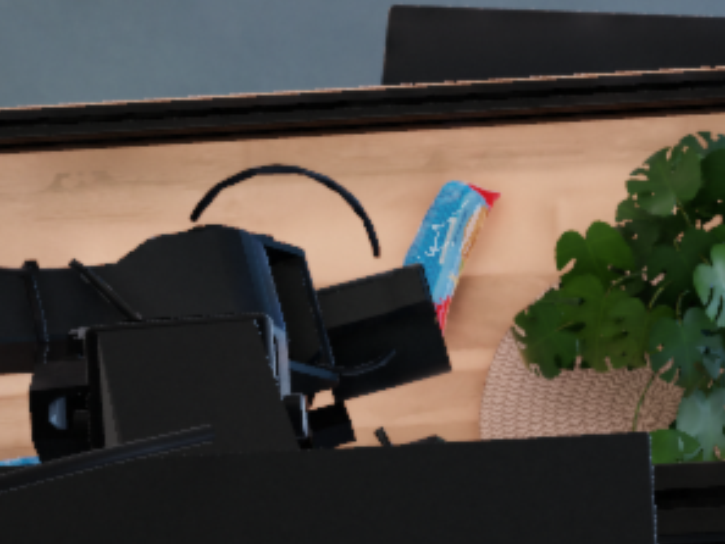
measured distance the spot at (406, 301) to the green potted plant located at (718, 315): 0.28 m.
the green potted plant located at (718, 315) range from camera: 2.07 m.
distance from camera to the spot at (428, 79): 2.69 m.
